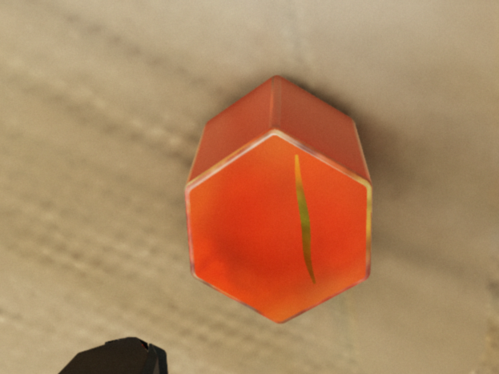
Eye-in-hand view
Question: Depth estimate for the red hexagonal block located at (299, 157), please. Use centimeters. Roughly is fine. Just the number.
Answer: 14

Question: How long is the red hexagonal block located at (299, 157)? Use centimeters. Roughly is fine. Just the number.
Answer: 6

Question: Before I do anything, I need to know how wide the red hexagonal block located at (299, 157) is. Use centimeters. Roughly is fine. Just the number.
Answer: 4

